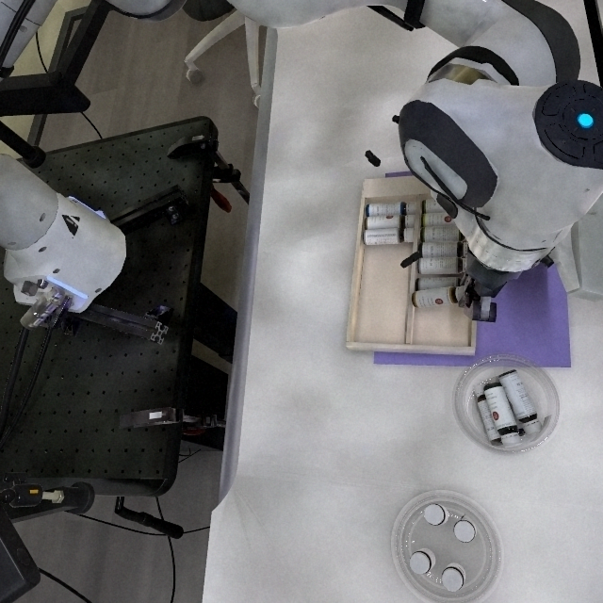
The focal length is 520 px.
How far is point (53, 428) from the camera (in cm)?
83.8
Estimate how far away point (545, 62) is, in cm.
44.0
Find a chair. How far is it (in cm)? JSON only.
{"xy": [253, 64], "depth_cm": 193.7}
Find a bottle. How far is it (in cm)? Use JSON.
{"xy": [522, 402], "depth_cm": 64.6}
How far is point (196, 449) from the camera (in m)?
1.550
